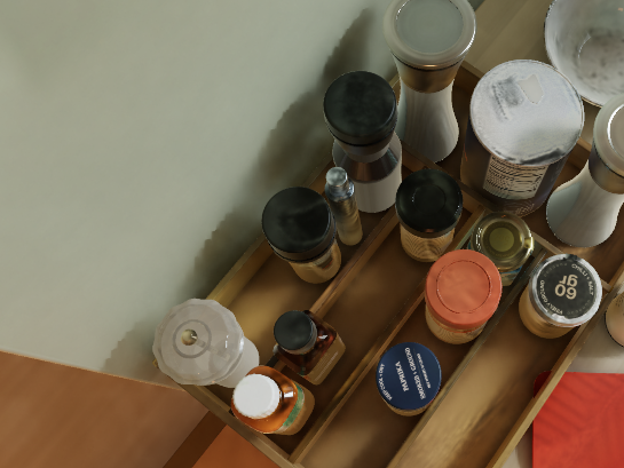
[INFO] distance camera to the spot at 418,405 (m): 0.532
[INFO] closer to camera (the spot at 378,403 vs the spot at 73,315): spot at 73,315
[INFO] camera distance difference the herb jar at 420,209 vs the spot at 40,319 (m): 0.092
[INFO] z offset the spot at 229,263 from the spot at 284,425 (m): 0.113
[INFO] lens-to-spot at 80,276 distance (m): 0.474
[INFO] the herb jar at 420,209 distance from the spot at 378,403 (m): 0.176
